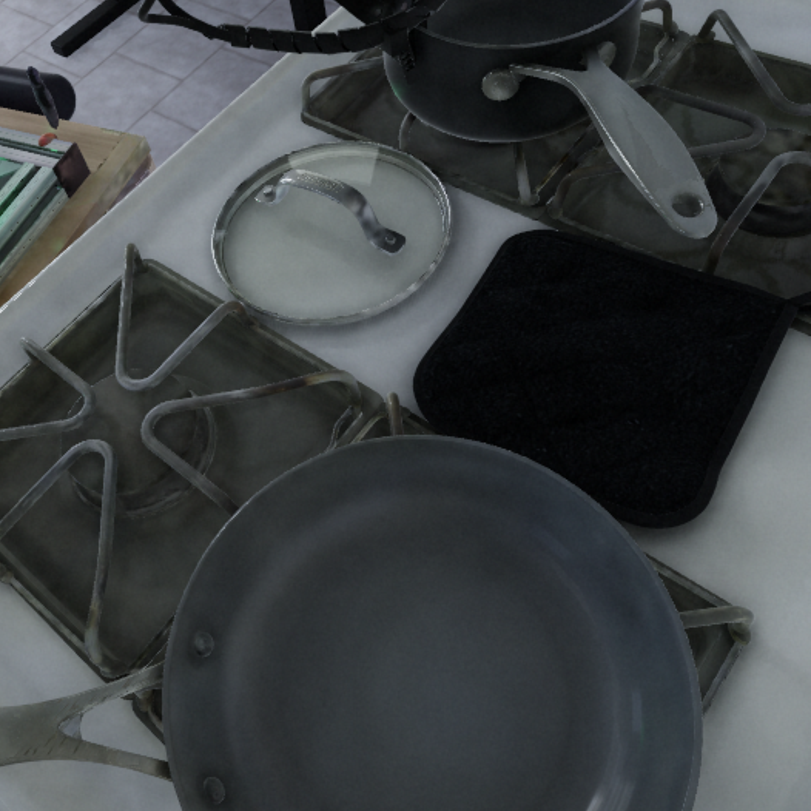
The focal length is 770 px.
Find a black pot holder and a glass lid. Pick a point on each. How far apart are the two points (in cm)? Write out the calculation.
Black pot holder: pixel (526, 364), depth: about 44.8 cm
Glass lid: pixel (286, 265), depth: about 51.7 cm
Difference across the image: about 15.7 cm
Depth difference = 51.7 - 44.8 = 6.9 cm
Straight-line distance = sqrt(difference across the image^2 + depth difference^2) = sqrt(15.7^2 + 6.9^2) = 17.1 cm
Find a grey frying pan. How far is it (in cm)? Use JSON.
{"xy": [454, 739], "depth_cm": 32.7}
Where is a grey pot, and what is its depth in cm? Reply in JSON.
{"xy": [494, 70], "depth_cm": 45.2}
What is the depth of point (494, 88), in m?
0.460
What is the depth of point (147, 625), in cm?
44.0
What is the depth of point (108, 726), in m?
0.394
